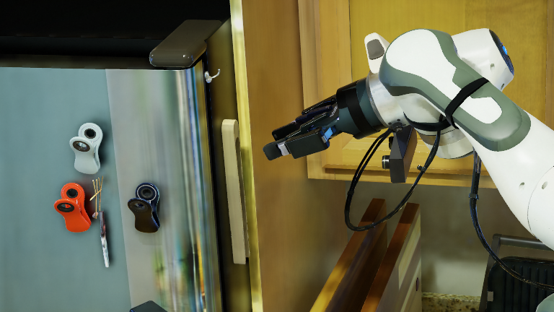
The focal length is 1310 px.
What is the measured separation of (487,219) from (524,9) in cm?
60.7

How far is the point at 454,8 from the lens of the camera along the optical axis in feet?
6.777

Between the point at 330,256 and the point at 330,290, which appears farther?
the point at 330,256

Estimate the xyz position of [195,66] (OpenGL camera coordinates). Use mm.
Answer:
(-108, 117, -1724)

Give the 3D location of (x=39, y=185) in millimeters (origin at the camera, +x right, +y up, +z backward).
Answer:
(-330, -42, -1823)

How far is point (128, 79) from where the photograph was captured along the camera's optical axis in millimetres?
1730

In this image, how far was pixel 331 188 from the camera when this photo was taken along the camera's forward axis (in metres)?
2.461

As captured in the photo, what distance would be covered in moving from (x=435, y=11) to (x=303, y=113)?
351mm

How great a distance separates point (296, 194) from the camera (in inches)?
86.49

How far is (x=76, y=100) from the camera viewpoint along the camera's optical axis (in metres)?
1.759

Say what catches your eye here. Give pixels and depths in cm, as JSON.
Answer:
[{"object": "black clamp", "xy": [145, 206], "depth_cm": 175.2}, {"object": "wooden cutting board", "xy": [397, 296], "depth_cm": 229.9}, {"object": "orange clamp", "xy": [78, 219], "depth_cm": 180.2}, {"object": "white clip", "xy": [91, 146], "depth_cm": 173.5}]

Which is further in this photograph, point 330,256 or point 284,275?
point 330,256

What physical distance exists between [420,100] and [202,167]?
34.3 cm

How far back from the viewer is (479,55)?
65.78 inches

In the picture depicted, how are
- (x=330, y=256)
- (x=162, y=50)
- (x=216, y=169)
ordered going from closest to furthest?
1. (x=162, y=50)
2. (x=216, y=169)
3. (x=330, y=256)

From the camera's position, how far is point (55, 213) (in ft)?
6.016

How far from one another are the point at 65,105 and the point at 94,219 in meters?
0.169

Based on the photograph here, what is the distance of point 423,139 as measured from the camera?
1.655 metres
